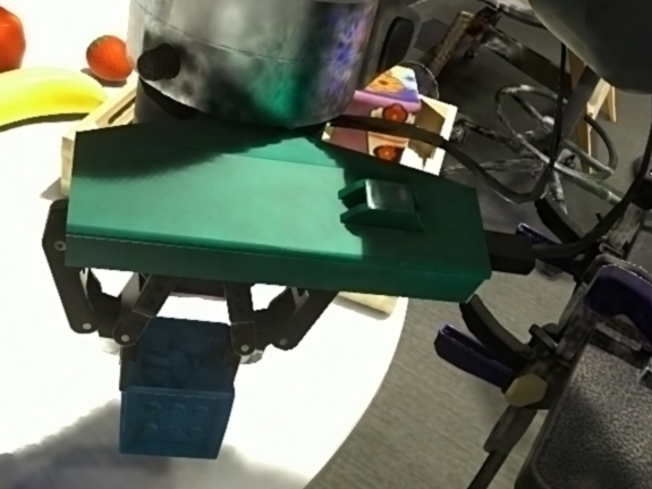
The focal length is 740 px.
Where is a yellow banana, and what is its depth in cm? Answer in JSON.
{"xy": [81, 91], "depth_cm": 65.1}
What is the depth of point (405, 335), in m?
1.718
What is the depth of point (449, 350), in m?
0.645
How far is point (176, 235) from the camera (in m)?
0.207
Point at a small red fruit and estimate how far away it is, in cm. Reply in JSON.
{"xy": [99, 58], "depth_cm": 71.1}
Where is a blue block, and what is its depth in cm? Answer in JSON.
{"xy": [187, 385], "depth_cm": 37.0}
